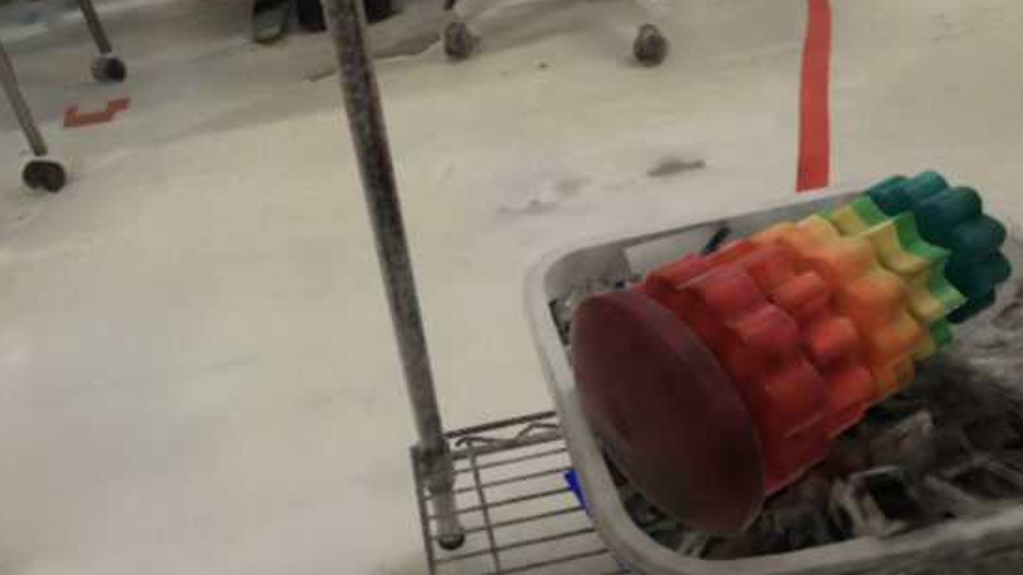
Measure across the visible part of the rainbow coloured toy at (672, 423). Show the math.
Actual size ≈ 14.7 cm
Opposite edges: (588, 297), (742, 528)
Size in pixels = √((742 - 588)² + (528 - 297)²) = 278 px
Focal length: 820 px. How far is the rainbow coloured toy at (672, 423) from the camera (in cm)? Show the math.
Distance from the camera = focal length · actual size / size in pixels = 820 · 14.7 / 278 = 43.4 cm
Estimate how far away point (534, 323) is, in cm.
59.3
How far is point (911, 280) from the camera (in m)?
0.457
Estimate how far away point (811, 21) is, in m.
1.546
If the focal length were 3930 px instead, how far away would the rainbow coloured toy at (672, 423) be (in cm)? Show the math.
Distance from the camera = focal length · actual size / size in pixels = 3930 · 14.7 / 278 = 207.8 cm
